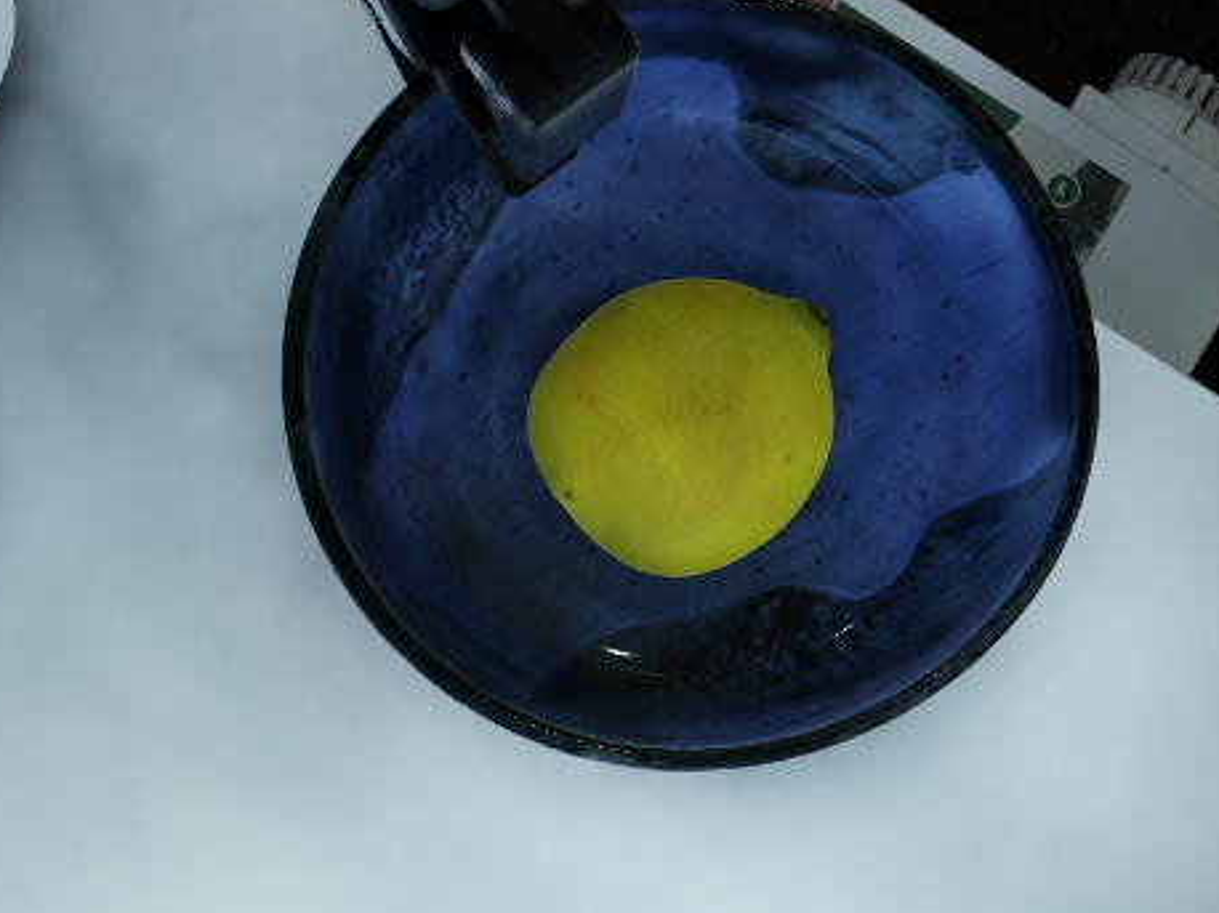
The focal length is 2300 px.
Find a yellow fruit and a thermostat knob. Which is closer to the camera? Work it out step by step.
Yellow fruit: pixel (656, 416), depth ≈ 51.3 cm
Thermostat knob: pixel (1172, 83), depth ≈ 80.8 cm
Compare the depths: 51.3 < 80.8
Closer to the camera: yellow fruit
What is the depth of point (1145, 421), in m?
0.607
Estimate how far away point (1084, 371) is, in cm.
54.2
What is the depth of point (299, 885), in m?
0.566
